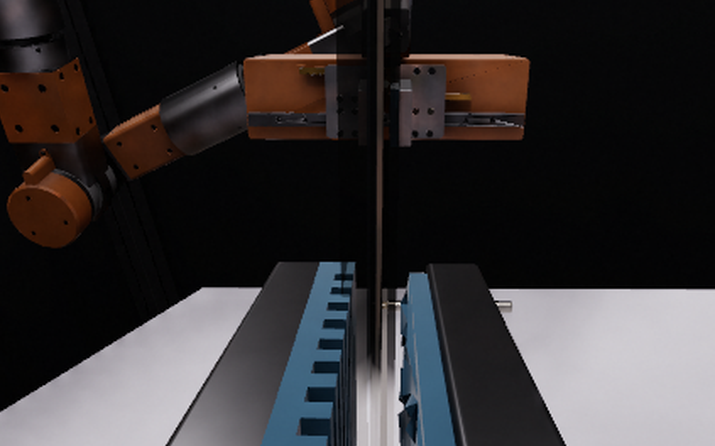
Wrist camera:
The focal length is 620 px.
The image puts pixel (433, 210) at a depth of 115.5cm.
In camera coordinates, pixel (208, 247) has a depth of 146.9cm.
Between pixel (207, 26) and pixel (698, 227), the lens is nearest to pixel (698, 227).
